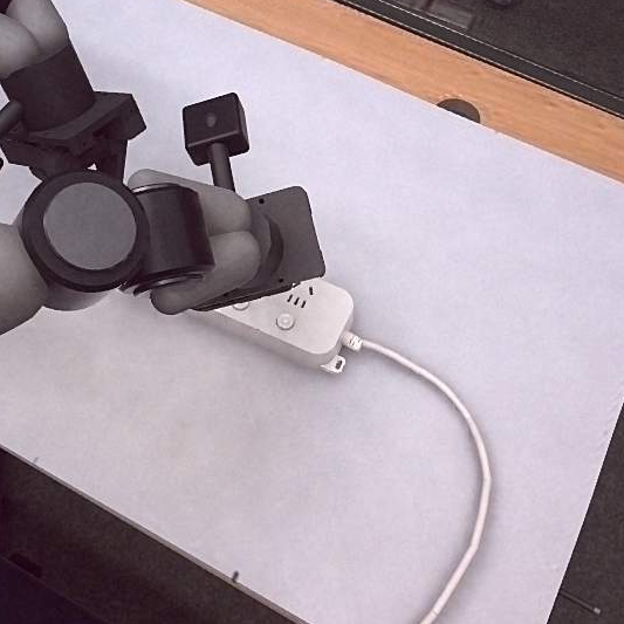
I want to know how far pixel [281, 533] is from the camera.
628 millimetres.
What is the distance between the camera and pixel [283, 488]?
644 millimetres.
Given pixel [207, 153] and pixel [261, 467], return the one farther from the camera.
Pixel [261, 467].
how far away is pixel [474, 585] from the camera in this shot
617 millimetres.
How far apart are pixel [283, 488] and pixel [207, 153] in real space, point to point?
268 millimetres.
